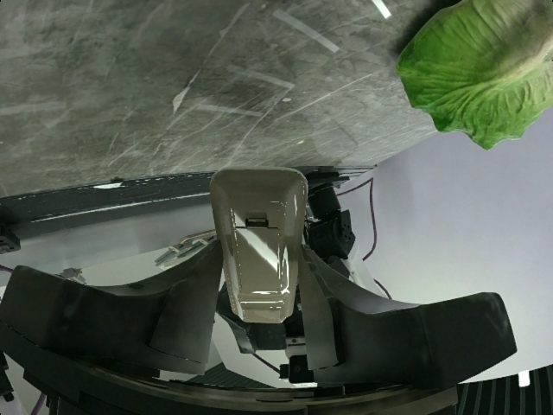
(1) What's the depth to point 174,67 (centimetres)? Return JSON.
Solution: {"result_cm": 10.5}
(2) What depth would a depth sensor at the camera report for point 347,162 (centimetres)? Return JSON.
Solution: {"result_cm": 49.3}
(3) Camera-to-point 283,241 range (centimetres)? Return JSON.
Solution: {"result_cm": 12.3}
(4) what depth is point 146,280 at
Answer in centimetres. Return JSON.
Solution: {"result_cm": 7.4}
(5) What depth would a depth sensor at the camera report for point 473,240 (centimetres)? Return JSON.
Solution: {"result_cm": 50.7}
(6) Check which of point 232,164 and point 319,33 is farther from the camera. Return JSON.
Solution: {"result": "point 232,164"}
